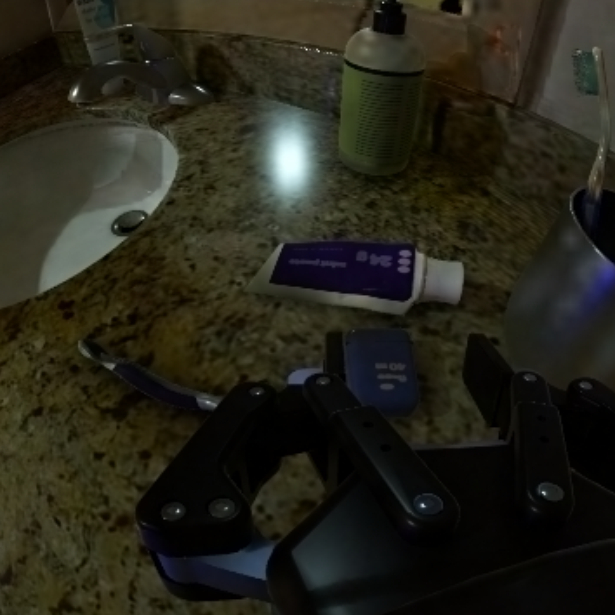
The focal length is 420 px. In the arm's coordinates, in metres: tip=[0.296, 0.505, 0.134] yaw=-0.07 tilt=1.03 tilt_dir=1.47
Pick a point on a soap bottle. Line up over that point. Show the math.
Soap bottle: at (386, 82)
Going straight down, the gripper lands at: (384, 403)
Error right in the image ≈ 0.014 m
Error up in the image ≈ 0.226 m
Image right, in the arm's axes = (cos(yaw), sin(yaw)) = (cos(-0.07), sin(-0.07)) = (0.998, -0.070)
Image up, in the arm's axes = (-sin(yaw), cos(yaw)) = (0.070, 0.998)
Move = error right × image right + error up × image up = 0.014 × (0.998, -0.070) + 0.226 × (0.070, 0.998) = (0.030, 0.225) m
Target = tip + move = (0.296, 0.505) + (0.030, 0.225) = (0.326, 0.730) m
Length of the move = √(0.030² + 0.225²) = 0.227 m
Already lined up (within 0.02 m)? 0.227 ≥ 0.02, so no
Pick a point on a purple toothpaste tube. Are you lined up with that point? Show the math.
Purple toothpaste tube: at (299, 268)
Going straight down, the gripper lands at: (384, 403)
Error right in the image ≈ -0.047 m
Error up in the image ≈ 0.101 m
Image right, in the arm's axes = (cos(yaw), sin(yaw)) = (cos(-0.07), sin(-0.07)) = (0.998, -0.070)
Image up, in the arm's axes = (-sin(yaw), cos(yaw)) = (0.070, 0.998)
Move = error right × image right + error up × image up = -0.047 × (0.998, -0.070) + 0.101 × (0.070, 0.998) = (-0.040, 0.104) m
Target = tip + move = (0.296, 0.505) + (-0.040, 0.104) = (0.256, 0.609) m
Length of the move = √((-0.040)² + 0.104²) = 0.111 m
Lined up (within 0.02 m)? 0.111 ≥ 0.02, so no
